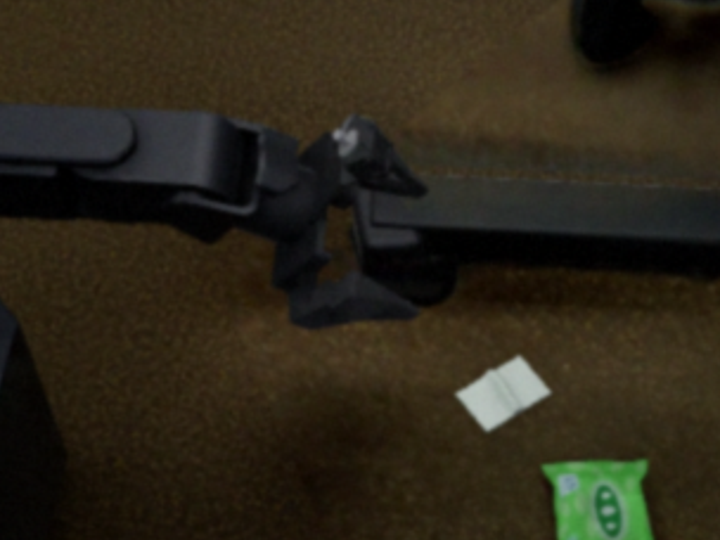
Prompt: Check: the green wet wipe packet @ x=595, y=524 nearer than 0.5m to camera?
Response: no

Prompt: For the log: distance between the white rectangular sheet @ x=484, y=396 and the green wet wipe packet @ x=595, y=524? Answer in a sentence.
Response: The actual distance between the white rectangular sheet @ x=484, y=396 and the green wet wipe packet @ x=595, y=524 is close to 0.18m.

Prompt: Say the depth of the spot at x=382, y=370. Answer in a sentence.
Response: The estimated depth of the spot at x=382, y=370 from the camera is 1.40m.

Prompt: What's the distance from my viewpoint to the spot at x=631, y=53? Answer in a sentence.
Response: Looking through the camera, the spot at x=631, y=53 is about 1.64m away.

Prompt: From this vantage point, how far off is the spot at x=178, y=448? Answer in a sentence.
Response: The spot at x=178, y=448 has a depth from the camera of 1.36m.

